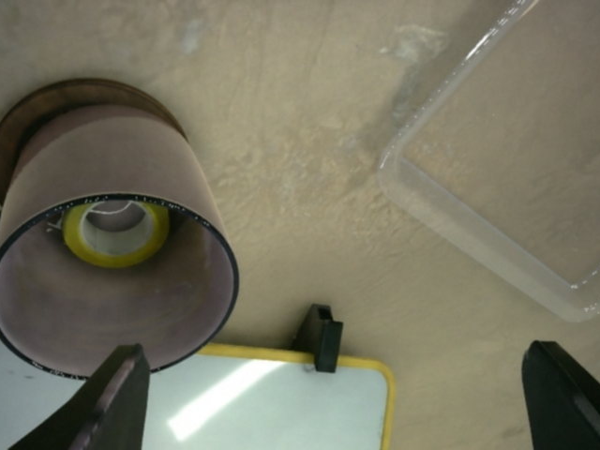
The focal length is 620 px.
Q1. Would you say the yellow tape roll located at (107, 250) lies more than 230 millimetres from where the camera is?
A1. yep

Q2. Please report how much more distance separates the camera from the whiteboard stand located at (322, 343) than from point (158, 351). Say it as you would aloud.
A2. one hundred six millimetres

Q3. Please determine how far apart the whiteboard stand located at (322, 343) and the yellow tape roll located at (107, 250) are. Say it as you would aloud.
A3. one hundred forty-two millimetres

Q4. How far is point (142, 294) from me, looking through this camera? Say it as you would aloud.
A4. two hundred ninety-one millimetres

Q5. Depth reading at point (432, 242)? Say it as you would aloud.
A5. three hundred ninety millimetres

